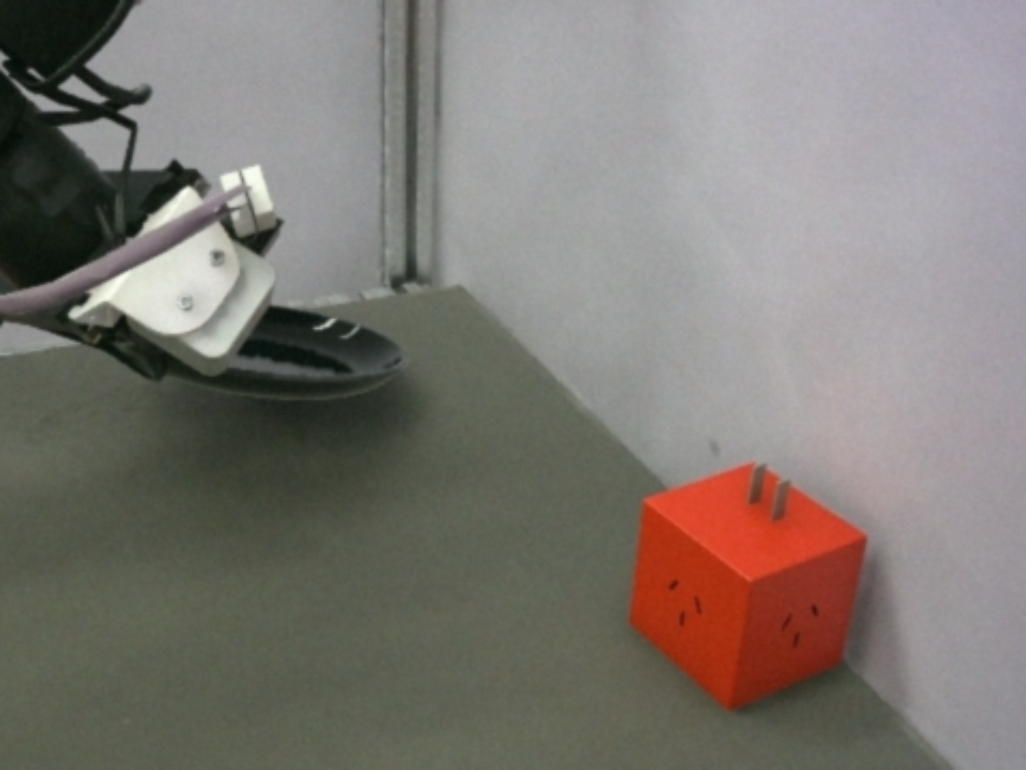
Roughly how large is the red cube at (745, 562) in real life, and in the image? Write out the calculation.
Physical size: about 9.4 cm
Endpoints: (716, 701), (766, 468)
Size in the image = sqrt((766 - 716)^2 + (701 - 468)^2) = 238 px
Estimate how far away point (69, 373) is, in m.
0.730
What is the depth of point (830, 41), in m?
0.473
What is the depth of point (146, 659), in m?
0.519
